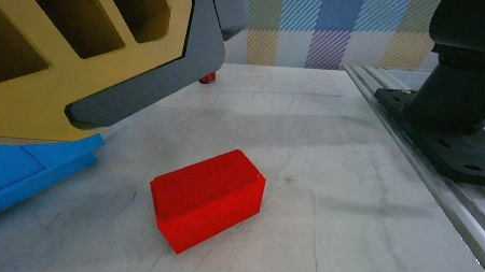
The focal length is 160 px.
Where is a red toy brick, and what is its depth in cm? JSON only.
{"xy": [191, 189], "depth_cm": 8.9}
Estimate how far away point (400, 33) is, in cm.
37.8
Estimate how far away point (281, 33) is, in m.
0.44
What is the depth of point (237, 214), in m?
0.11
